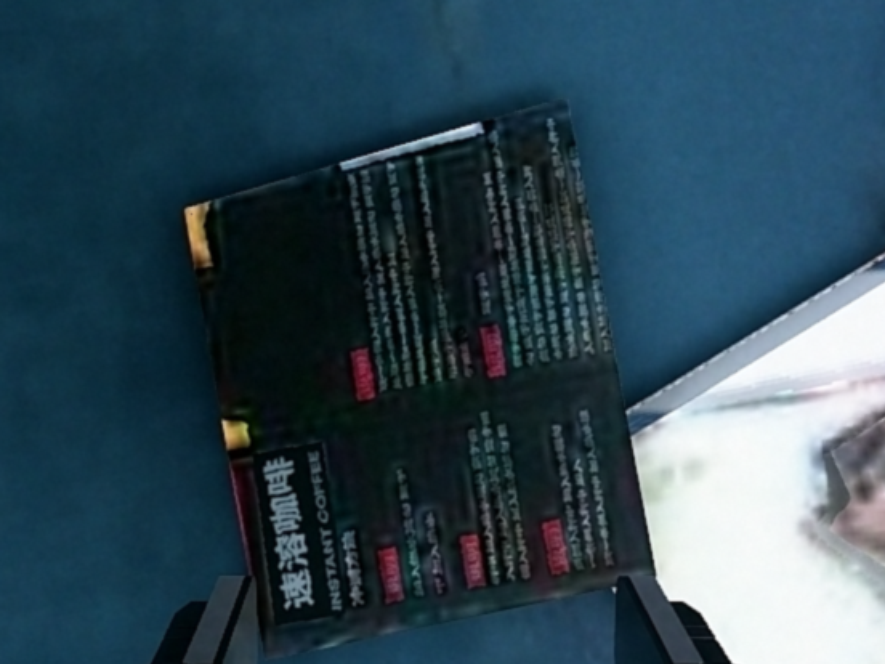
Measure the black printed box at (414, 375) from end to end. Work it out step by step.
True span ≈ 13.7 cm
Edges: (373, 152), (460, 618)
Span in pixels = √((460 − 373)² + (618 − 152)²) = 474 px
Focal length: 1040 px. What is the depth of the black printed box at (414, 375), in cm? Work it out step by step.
Depth = focal length × true span ÷ span in pixels = 1040 × 13.7 ÷ 474 = 30.1 cm
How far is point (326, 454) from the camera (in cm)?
30.4
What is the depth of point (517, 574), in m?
0.299
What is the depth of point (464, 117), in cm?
31.7
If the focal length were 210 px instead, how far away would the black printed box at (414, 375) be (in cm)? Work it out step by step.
Depth = focal length × true span ÷ span in pixels = 210 × 13.7 ÷ 474 = 6.1 cm
